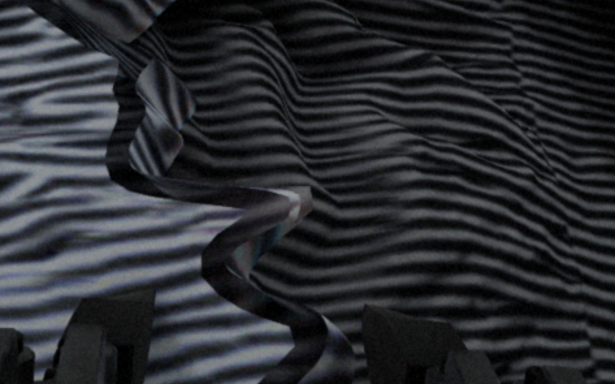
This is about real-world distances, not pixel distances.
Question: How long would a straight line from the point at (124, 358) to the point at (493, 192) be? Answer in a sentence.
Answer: The 3D distance between the point at (124, 358) and the point at (493, 192) comes to 177 millimetres.

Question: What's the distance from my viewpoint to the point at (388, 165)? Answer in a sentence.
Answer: The camera is separated from the point at (388, 165) by 320 millimetres.

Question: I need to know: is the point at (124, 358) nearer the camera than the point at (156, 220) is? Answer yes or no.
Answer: yes

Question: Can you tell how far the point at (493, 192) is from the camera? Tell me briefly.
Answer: The point at (493, 192) is at a depth of 323 millimetres.

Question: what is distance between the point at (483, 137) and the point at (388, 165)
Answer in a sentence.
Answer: From the point at (483, 137) to the point at (388, 165) it is 40 millimetres.

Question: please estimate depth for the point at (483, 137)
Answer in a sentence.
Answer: Relative to the camera, the point at (483, 137) sits at a depth of 342 millimetres.

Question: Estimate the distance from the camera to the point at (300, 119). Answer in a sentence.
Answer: Relative to the camera, the point at (300, 119) sits at a depth of 348 millimetres.

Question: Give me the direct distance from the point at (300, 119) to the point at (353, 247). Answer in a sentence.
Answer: The distance separating the point at (300, 119) and the point at (353, 247) is roughly 59 millimetres.

